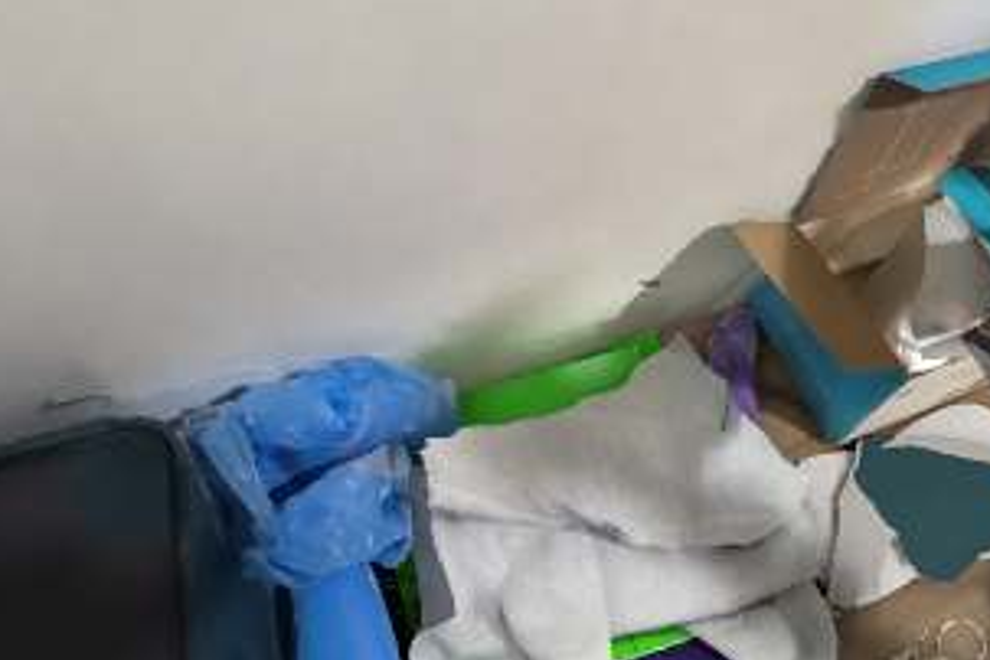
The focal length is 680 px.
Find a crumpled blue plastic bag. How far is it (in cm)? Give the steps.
Location: (302, 468)
Edge pixels: (305, 369), (362, 561)
Apparent span = √((362 - 305)² + (561 - 369)²) = 200 px
Real span ≈ 9.4 cm
Depth = focal length · real span / apparent span = 680 · 9.4 / 200 = 32.0 cm
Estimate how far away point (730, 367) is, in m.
0.448
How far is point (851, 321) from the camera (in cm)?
35.6
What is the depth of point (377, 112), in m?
0.226
